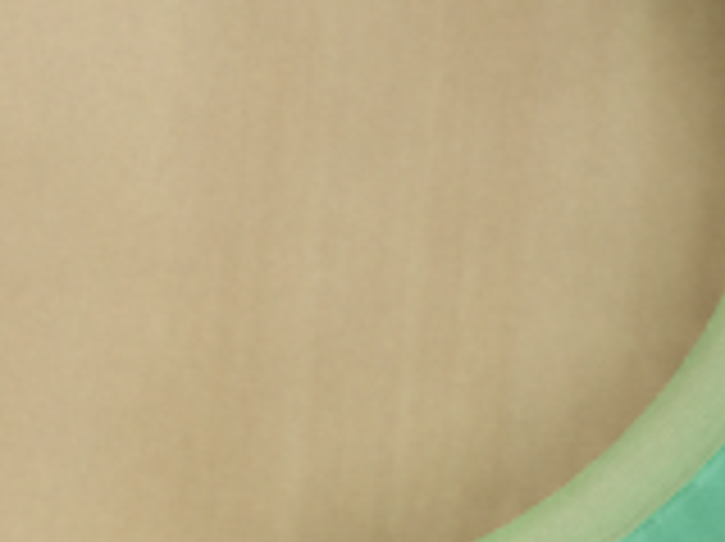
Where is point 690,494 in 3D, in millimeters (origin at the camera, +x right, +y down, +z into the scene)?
(20, 14, 158)

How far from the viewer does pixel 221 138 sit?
19.5 cm

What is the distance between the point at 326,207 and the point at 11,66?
0.026 m

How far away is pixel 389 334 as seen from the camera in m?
0.195

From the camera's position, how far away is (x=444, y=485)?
19.5 cm

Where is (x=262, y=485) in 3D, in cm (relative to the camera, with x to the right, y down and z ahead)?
(-0.8, 1.6, 19.5)

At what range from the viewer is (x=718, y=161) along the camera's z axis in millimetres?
195

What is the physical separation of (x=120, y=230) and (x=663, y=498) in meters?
0.054

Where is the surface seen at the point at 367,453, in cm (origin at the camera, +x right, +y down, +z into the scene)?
(0.0, 1.4, 19.5)

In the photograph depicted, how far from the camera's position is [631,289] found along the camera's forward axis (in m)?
0.195

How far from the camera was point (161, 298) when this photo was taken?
194mm

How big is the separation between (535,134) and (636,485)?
35mm

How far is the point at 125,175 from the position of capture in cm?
19.4

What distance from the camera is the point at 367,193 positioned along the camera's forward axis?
0.639ft

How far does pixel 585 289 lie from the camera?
195 millimetres
